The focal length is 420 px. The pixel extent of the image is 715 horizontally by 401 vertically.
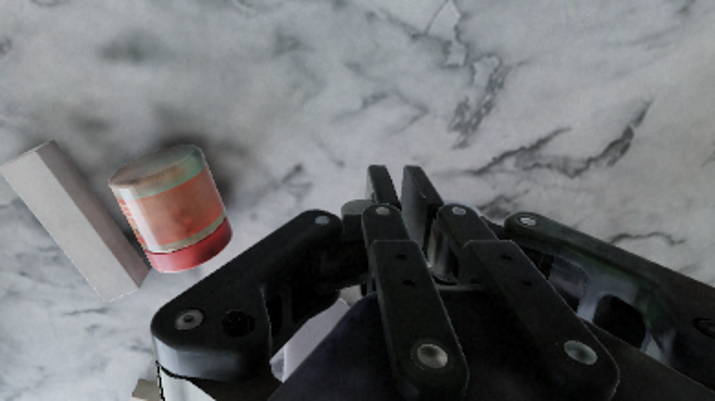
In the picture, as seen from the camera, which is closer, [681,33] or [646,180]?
[681,33]

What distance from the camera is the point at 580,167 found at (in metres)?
0.26

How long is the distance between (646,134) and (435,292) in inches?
8.97

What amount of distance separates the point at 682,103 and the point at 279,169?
22.9 centimetres

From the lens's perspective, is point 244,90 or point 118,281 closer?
point 244,90

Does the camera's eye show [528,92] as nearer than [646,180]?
Yes

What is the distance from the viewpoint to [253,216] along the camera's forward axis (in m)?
0.24

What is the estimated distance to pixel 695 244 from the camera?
0.29 m

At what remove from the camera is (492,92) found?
0.23 m

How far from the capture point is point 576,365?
0.244 ft

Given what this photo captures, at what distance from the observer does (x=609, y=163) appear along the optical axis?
0.26 meters

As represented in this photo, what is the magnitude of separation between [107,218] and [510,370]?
0.23 meters

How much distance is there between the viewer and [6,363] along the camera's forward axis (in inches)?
10.77

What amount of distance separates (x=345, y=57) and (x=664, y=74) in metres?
0.17

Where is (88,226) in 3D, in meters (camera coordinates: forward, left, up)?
(0.215, 0.146, -0.013)

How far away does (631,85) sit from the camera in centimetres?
23.5

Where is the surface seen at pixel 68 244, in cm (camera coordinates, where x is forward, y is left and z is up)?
(21.9, 15.9, -2.3)
